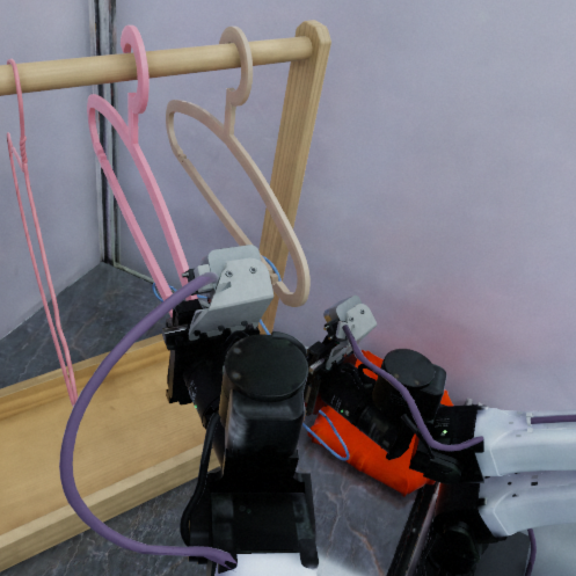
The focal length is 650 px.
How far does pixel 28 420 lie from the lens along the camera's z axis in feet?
3.144

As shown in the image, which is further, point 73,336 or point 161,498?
point 73,336

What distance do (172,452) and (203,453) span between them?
1.750ft

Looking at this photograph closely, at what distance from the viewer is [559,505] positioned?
0.722 metres

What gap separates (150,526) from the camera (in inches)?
33.98

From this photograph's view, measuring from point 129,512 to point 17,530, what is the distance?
0.478ft

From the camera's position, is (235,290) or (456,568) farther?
(456,568)

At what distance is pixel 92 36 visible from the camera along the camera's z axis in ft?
3.345

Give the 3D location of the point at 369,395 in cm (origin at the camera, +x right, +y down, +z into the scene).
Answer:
(9.2, 12.2, 74.2)

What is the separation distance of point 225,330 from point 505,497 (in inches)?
16.81

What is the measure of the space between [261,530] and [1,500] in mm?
579

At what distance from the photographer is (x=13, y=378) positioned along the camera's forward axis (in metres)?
1.017

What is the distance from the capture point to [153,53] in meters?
0.620

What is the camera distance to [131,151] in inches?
26.34

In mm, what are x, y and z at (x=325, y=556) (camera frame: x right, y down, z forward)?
(49, 357, 867)

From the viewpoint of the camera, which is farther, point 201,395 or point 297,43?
point 297,43

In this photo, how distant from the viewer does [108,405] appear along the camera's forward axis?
3.282ft
